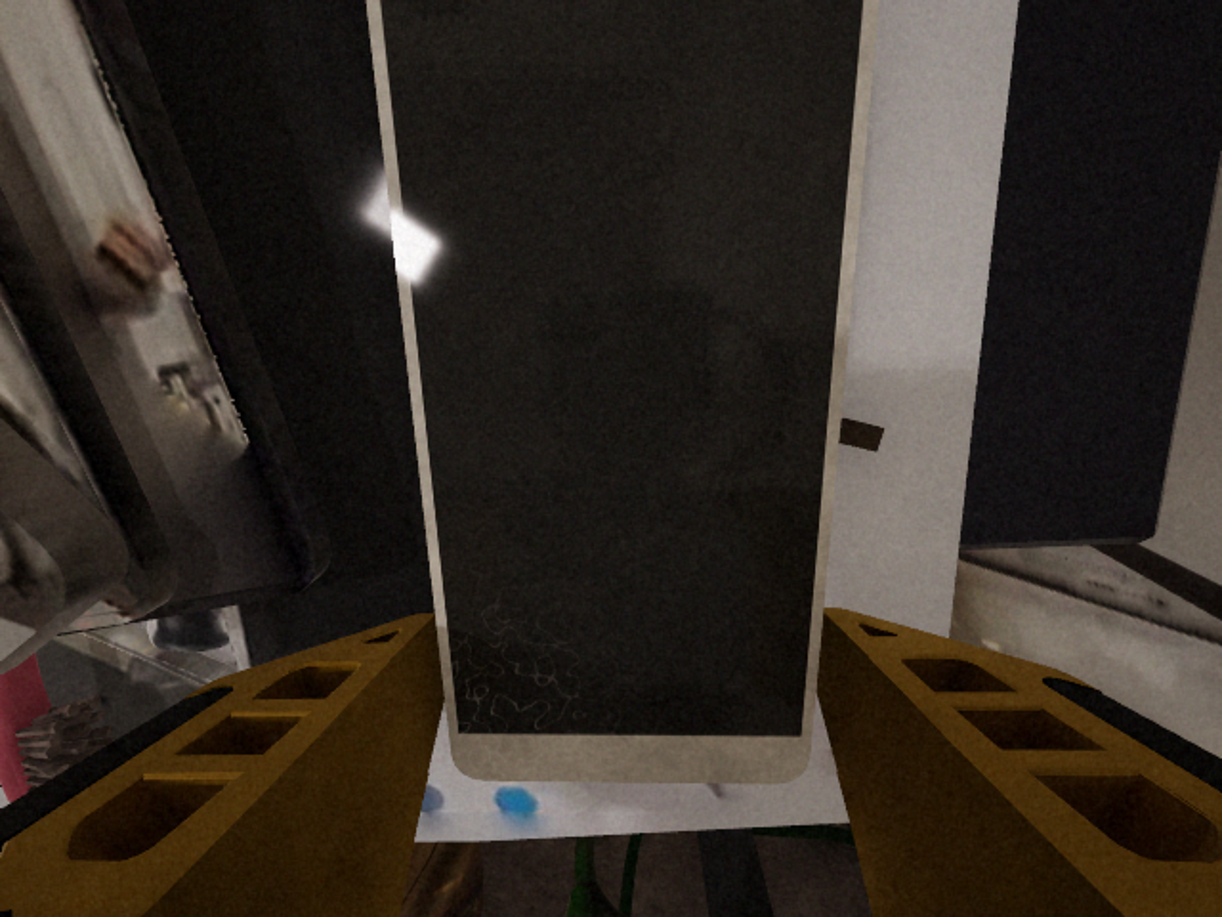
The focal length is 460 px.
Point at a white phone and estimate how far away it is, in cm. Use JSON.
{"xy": [589, 356], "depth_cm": 7.6}
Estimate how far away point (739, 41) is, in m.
0.065
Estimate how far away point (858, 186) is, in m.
0.069
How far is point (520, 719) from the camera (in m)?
0.091
